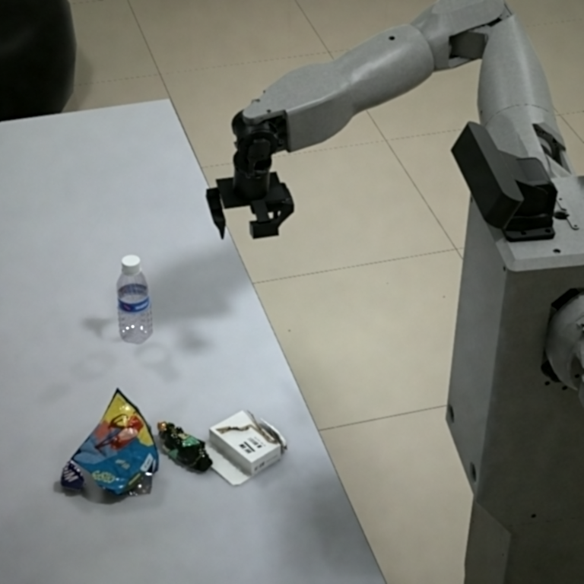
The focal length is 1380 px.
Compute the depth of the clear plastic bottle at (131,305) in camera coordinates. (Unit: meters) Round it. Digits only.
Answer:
2.3
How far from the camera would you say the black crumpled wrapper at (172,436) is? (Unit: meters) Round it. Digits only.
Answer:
2.2
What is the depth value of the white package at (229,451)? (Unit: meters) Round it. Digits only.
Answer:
2.2
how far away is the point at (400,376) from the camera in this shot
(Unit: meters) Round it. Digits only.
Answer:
3.5
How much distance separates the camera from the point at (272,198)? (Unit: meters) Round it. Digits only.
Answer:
2.2
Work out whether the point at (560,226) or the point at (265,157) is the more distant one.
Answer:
point at (265,157)
